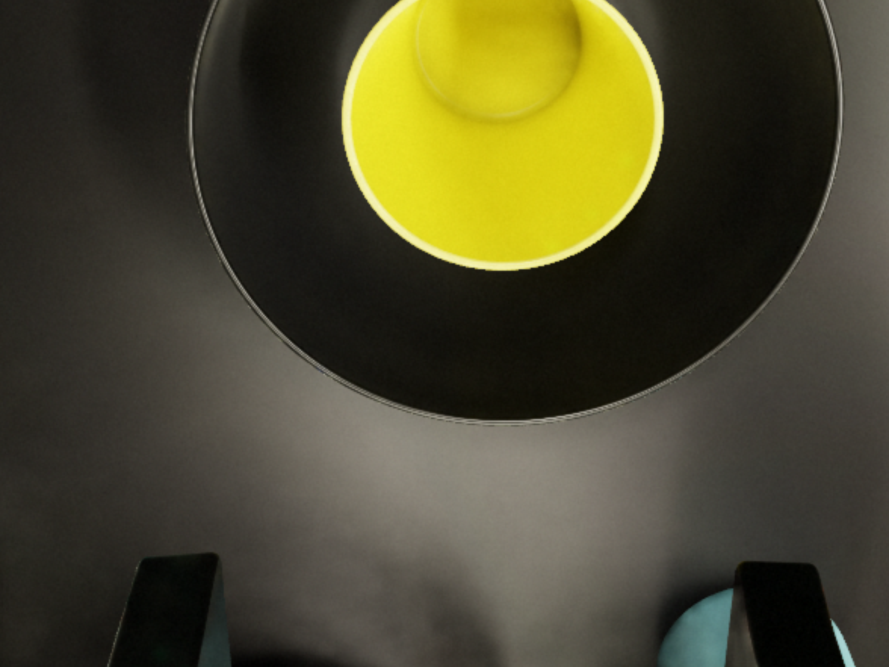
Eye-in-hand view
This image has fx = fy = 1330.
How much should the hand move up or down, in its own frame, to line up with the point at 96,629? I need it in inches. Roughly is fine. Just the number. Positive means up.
-11

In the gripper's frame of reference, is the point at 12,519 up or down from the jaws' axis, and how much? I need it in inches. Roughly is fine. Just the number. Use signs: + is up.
-9

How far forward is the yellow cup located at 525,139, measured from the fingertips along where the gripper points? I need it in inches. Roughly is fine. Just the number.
11

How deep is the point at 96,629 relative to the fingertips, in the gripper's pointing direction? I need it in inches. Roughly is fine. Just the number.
11

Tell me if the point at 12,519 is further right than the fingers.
No.

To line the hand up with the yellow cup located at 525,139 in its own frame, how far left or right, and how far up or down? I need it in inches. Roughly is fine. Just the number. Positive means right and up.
+1, -3

